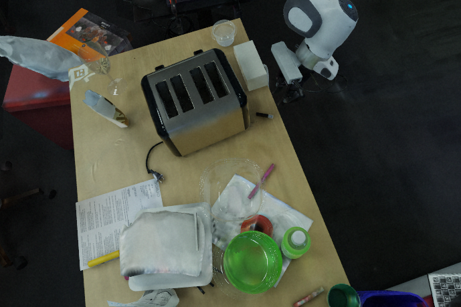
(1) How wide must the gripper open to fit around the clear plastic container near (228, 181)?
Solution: roughly 0.192m
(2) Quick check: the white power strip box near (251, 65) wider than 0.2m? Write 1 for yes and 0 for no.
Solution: 0
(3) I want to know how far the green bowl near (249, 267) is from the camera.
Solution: Maybe 0.801m.
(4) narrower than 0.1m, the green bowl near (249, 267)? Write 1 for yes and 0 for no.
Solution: 0
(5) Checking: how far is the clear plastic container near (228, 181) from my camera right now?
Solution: About 0.981m.
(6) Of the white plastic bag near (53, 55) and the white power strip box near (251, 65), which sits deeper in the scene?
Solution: It would be the white plastic bag.
